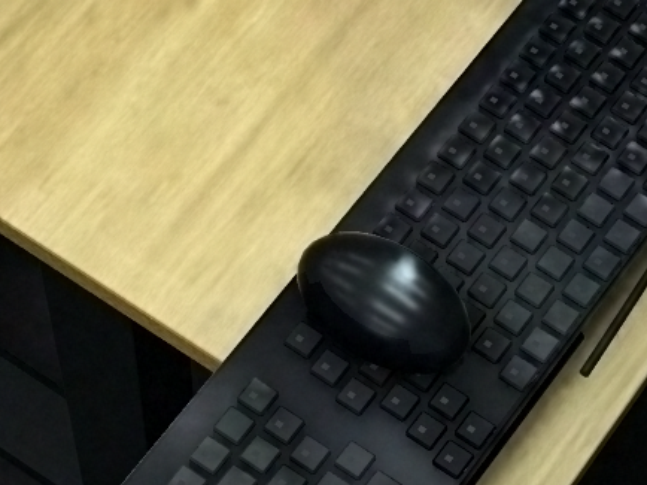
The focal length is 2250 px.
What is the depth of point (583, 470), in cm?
117.4
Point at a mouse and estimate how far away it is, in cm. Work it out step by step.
Pixel: (360, 278)
Opposite edges: (299, 260), (468, 344)
Size in the image = √((468 − 299)² + (344 − 260)²) = 189 px
Real size ≈ 9.2 cm
Distance from the camera = focal length × real size ÷ size in the image = 2250 × 9.2 ÷ 189 = 109.5 cm
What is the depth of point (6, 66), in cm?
123.5
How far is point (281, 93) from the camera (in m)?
1.241
